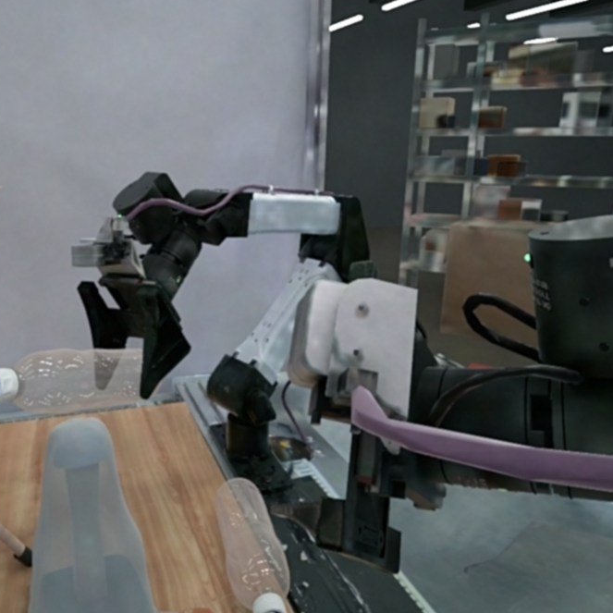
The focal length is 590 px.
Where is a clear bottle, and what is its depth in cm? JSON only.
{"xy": [116, 382], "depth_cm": 61.9}
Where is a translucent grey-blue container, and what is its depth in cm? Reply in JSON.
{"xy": [78, 606], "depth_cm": 52.1}
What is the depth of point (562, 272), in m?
0.235
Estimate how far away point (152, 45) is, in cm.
103.9
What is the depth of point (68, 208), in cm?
106.2
